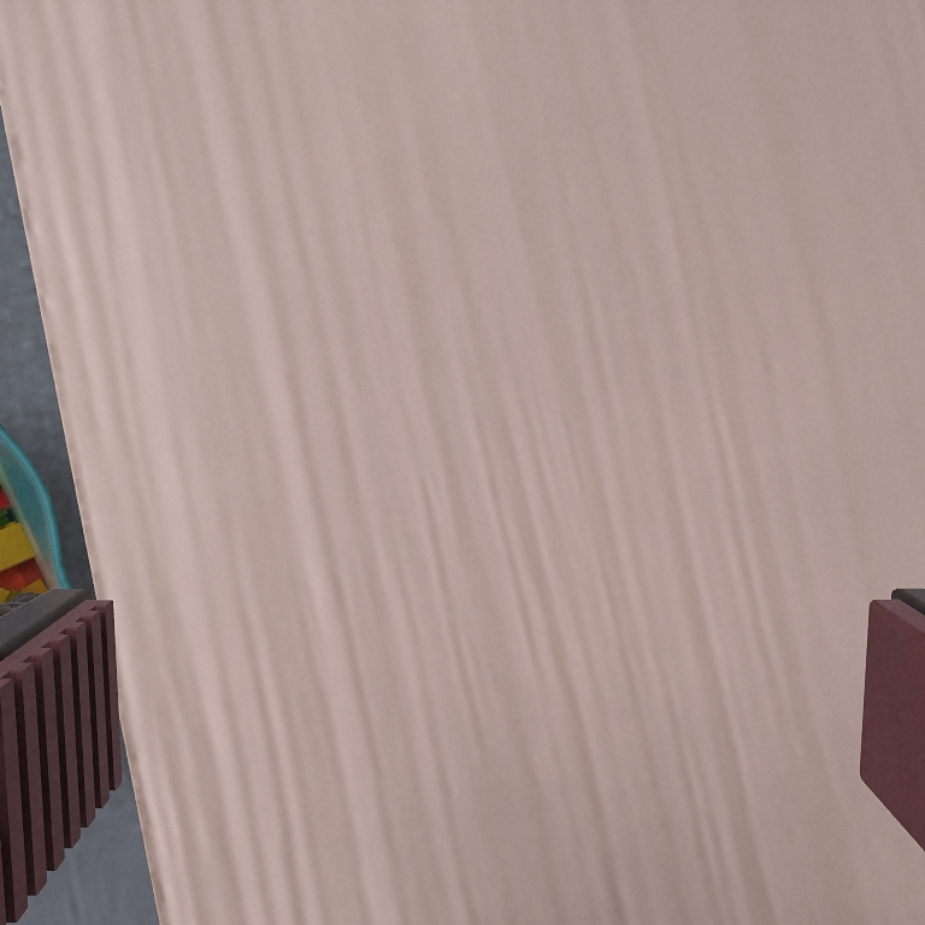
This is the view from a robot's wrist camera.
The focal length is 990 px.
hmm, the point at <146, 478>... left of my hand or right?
left

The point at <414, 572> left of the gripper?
Yes

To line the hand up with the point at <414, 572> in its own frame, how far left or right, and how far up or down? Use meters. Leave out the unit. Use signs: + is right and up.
[-0.017, -0.030]

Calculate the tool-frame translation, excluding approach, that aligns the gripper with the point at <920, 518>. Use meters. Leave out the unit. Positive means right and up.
[0.161, -0.028]

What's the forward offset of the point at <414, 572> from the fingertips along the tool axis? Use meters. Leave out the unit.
0.158

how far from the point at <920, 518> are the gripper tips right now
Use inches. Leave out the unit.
11.1

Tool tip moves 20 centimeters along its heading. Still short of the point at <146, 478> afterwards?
No

